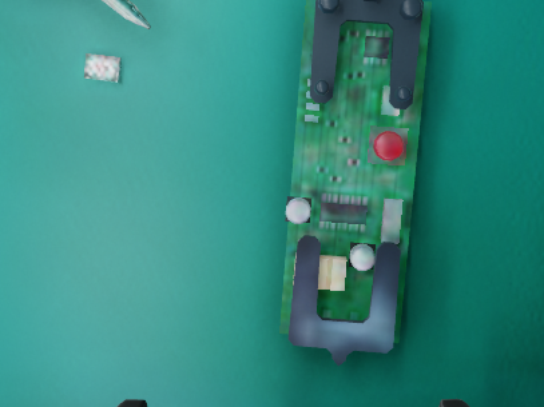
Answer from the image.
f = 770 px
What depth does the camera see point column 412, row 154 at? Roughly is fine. It's roughly 16 centimeters from the lens.
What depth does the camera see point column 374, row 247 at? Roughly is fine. It's roughly 17 centimeters from the lens.
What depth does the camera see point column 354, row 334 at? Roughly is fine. It's roughly 16 centimeters from the lens.
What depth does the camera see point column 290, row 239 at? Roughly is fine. It's roughly 17 centimeters from the lens.
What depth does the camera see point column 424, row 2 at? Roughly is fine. It's roughly 16 centimeters from the lens.
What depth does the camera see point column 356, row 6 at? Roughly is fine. It's roughly 16 centimeters from the lens.
